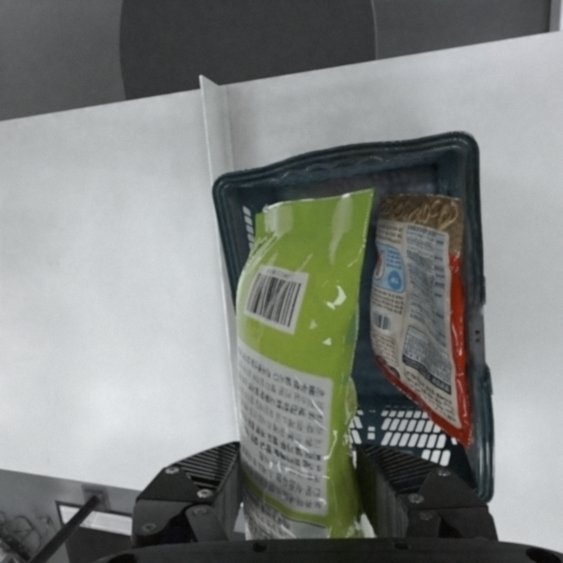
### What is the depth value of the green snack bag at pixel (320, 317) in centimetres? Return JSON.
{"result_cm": 12.1}

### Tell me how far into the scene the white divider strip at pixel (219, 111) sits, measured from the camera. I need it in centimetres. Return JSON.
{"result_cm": 45.1}

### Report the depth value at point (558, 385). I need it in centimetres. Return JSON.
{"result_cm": 43.1}

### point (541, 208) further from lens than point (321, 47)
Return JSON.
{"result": false}

